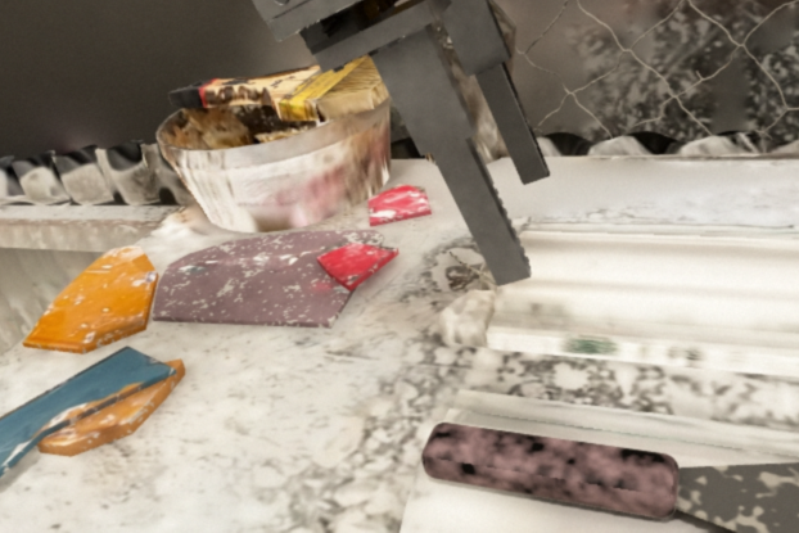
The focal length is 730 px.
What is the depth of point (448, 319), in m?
0.423
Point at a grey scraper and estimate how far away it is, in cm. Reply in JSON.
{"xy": [567, 473], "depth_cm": 27.9}
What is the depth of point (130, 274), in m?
0.560
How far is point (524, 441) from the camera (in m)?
0.296
